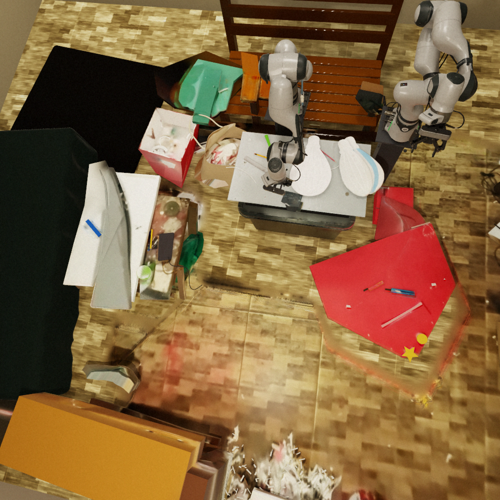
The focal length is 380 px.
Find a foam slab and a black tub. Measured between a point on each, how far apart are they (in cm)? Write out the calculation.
Foam slab: pixel (80, 272), depth: about 224.3 cm
Black tub: pixel (332, 223), depth: about 229.4 cm
Difference in the image plane: about 151.0 cm
Depth difference = 229.4 - 224.3 = 5.1 cm
Straight-line distance = sqrt(difference in the image plane^2 + depth difference^2) = sqrt(151.0^2 + 5.1^2) = 151.1 cm
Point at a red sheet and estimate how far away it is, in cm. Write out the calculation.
Position in the image: (387, 263)
Edge pixels: (334, 321), (453, 276)
Size in pixels = sqrt((453 - 334)^2 + (321 - 276)^2) = 127 px
Actual size: about 79.9 cm
Distance = focal length * actual size / size in pixels = 380 * 79.9 / 127 = 239.1 cm
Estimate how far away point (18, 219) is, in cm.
255.5
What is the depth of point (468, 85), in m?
1.562
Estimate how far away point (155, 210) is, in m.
2.365
